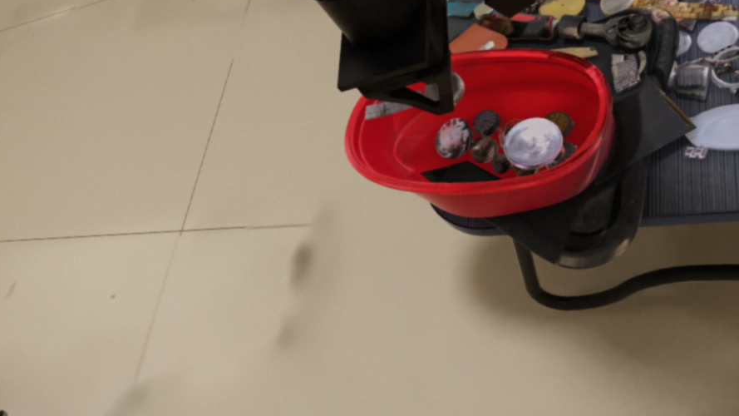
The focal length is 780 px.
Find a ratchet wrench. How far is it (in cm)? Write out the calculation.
Pixel: (539, 28)
Opposite edges: (492, 30), (651, 31)
Size in the image = √((651 - 492)² + (31 - 30)²) = 159 px
Physical size ≈ 13.9 cm
Distance = focal length · physical size / size in the image = 780 · 13.9 / 159 = 68.2 cm
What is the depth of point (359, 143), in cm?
68.1
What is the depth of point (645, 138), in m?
0.593
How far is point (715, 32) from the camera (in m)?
0.619
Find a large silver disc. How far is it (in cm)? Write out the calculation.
Pixel: (542, 148)
Opposite edges: (504, 153), (561, 134)
Size in the image = √((561 - 504)² + (153 - 134)²) = 60 px
Physical size ≈ 4.5 cm
Distance = focal length · physical size / size in the image = 780 · 4.5 / 60 = 58.5 cm
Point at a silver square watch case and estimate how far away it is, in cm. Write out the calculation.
Pixel: (697, 72)
Opposite edges: (670, 74), (709, 81)
Size in the image = √((709 - 670)² + (81 - 74)²) = 40 px
Physical size ≈ 2.9 cm
Distance = focal length · physical size / size in the image = 780 · 2.9 / 40 = 56.5 cm
